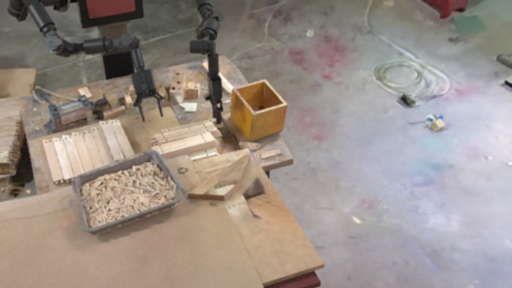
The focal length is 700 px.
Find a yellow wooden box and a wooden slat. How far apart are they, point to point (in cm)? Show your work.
Yellow wooden box: pixel (273, 122), depth ≈ 314.7 cm
Wooden slat: pixel (100, 137), depth ≈ 318.1 cm
Difference across the image ≈ 78.9 cm
Depth difference = 318.1 − 314.7 = 3.4 cm
Straight-line distance = √(difference across the image² + depth difference²) = √(78.9² + 3.4²) = 79.0 cm
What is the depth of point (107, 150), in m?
3.11
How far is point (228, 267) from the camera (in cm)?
252.5
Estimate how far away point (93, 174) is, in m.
2.85
